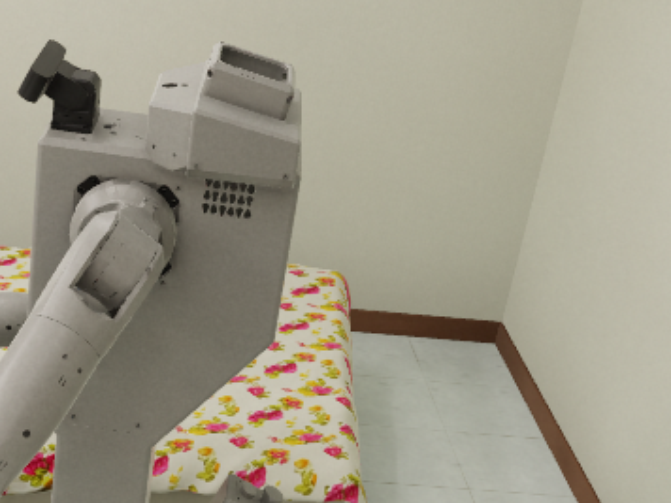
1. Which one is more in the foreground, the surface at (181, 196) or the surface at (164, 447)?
the surface at (181, 196)
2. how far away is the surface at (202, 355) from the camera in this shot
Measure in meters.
approximately 2.05 meters
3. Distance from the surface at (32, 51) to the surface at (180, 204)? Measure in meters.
approximately 2.14 meters
